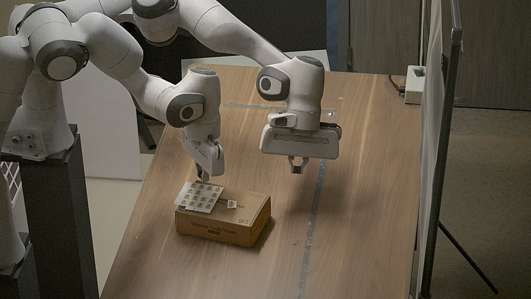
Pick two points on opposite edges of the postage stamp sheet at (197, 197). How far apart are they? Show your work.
Physical size ≈ 10.2 cm
Opposite edges: (178, 194), (216, 200)
Size in the image = sqrt((216 - 178)^2 + (200 - 194)^2) = 38 px
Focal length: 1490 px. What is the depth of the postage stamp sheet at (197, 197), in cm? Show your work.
Depth = focal length * physical size / size in the image = 1490 * 10.2 / 38 = 399.9 cm
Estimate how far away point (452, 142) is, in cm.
563.0
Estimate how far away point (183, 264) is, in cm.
368.5
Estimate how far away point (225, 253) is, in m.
3.717
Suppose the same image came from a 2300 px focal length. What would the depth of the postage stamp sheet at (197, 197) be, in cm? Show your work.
Depth = focal length * physical size / size in the image = 2300 * 10.2 / 38 = 617.4 cm
